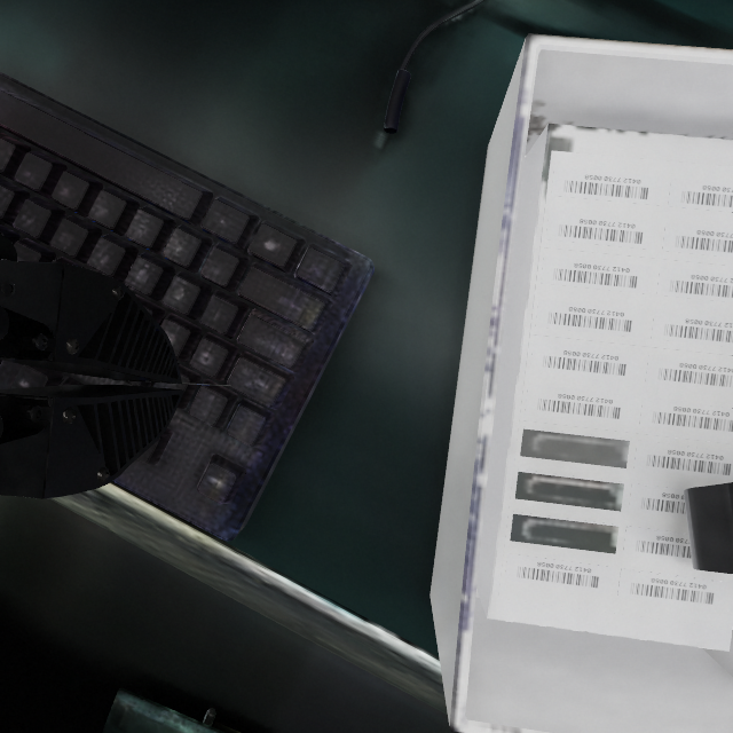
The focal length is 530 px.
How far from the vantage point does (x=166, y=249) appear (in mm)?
237

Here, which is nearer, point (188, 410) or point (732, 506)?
point (732, 506)

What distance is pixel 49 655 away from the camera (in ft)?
0.91

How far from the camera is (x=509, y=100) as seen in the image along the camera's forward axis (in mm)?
189

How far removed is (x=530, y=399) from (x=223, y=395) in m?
0.13

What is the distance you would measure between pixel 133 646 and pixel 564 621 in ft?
0.70

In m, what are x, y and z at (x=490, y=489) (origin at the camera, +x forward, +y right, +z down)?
(0.228, 0.053, 0.053)

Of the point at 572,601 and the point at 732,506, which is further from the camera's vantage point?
the point at 572,601

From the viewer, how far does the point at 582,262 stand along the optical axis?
200 millimetres

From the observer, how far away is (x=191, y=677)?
274mm

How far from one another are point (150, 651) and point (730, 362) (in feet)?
0.98

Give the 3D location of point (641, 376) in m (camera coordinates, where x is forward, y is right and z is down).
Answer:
(0.201, 0.104, 0.004)

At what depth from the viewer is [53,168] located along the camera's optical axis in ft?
0.79

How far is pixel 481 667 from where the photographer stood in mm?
199

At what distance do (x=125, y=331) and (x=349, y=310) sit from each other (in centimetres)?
11.4

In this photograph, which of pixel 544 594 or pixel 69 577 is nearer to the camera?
pixel 544 594

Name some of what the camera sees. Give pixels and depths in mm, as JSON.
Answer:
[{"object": "small black plug cable", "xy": [396, 104], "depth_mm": 246}, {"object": "grey label", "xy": [578, 494], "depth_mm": 203}, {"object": "white label sheet", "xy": [643, 310], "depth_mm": 200}]

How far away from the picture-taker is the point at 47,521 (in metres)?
0.28
